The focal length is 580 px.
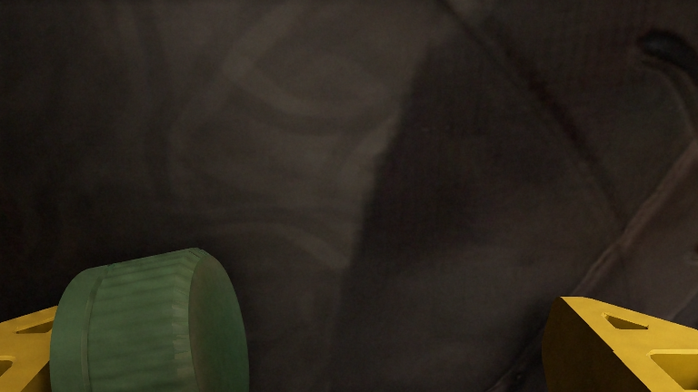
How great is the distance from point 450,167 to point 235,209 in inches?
1.29

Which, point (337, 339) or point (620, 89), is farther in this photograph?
point (337, 339)

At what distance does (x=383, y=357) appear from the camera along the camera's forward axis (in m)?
0.11

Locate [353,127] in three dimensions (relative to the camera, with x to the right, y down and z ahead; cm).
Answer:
(0.1, -1.0, 8.1)

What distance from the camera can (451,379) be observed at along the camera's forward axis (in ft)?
0.38

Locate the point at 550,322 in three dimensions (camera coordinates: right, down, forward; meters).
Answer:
(0.035, 0.022, 0.100)

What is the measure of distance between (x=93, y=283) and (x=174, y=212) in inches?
0.62

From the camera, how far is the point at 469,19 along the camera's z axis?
0.07 meters

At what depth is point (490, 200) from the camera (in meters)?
0.09

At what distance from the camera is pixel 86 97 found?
75mm

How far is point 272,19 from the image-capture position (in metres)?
0.07

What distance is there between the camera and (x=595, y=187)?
0.296 ft

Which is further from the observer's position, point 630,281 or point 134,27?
point 630,281

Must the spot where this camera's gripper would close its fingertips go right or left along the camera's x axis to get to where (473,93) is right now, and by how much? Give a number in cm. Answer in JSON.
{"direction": "right", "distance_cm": 1.9}

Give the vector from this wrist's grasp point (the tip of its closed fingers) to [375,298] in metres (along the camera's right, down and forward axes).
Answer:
(0.007, -0.002, 0.002)

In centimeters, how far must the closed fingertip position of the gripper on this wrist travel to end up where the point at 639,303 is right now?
5.6

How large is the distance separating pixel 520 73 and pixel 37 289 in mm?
81

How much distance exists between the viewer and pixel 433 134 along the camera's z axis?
83 millimetres

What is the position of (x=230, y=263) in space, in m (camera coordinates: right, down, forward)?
(-0.019, 0.011, 0.094)

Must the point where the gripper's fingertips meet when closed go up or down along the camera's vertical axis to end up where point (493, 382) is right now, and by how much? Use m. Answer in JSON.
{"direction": "down", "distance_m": 0.018}

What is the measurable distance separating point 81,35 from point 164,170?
21mm

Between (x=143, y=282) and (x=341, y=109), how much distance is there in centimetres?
3.5

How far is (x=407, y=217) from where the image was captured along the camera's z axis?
0.300ft

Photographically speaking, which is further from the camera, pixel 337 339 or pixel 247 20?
pixel 337 339

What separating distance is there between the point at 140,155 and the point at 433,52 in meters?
0.04
